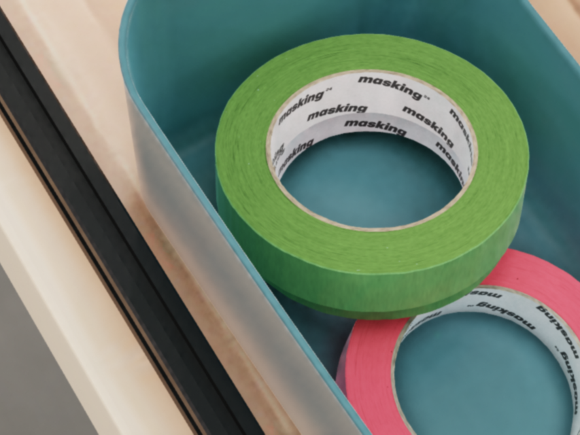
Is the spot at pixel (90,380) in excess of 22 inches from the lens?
Yes.

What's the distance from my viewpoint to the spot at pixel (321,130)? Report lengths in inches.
Seen from the camera, the spot at pixel (321,130) lies at a depth of 31.9 inches.

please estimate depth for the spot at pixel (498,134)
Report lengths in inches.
The camera depth at the spot at pixel (498,134) is 29.6 inches.

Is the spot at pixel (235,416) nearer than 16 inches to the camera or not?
No.

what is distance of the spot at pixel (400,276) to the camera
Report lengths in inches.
From the lens, the spot at pixel (400,276) is about 28.0 inches away.

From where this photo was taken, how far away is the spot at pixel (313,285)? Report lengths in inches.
The distance from the camera to the spot at pixel (313,285) is 28.5 inches.

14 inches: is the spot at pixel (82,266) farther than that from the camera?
Yes.

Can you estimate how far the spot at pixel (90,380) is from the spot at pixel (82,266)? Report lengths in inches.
A straight line from the spot at pixel (82,266) to the spot at pixel (90,380) would be 1.9 inches long.

